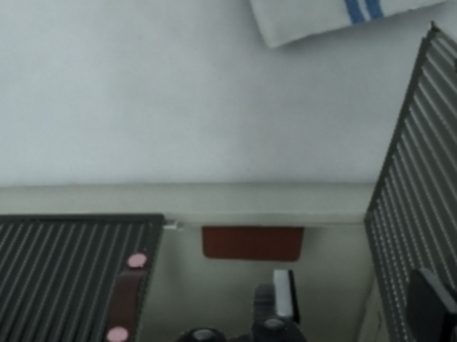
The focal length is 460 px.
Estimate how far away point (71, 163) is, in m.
0.44
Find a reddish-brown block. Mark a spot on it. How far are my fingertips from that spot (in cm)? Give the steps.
Where the fingertips would meet: pixel (348, 294), depth ≈ 16.5 cm
Reddish-brown block: pixel (270, 246), depth ≈ 44.9 cm
Ahead = object depth − fingertip depth = 44.9 − 16.5 = 28.4 cm
Right of the fingertips ≈ -1.1 cm
Down from the fingertips ≈ -0.7 cm
Straight-line distance = √(ahead² + right² + down²) = √(28.4² + (-1.1)² + (-0.7)²) = 28.4 cm
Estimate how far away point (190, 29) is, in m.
0.35
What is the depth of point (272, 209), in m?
0.42
